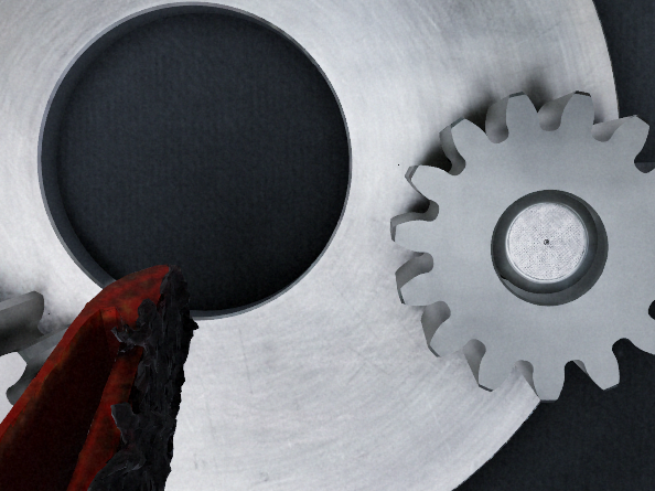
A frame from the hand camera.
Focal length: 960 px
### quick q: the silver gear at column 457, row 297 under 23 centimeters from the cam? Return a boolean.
true

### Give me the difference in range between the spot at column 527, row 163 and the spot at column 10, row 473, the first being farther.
approx. 5.2 centimeters

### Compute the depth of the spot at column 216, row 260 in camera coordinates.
approx. 16.5 centimeters

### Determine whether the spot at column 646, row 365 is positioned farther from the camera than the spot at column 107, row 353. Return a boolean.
true

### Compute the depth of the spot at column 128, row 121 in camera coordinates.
approx. 16.4 centimeters

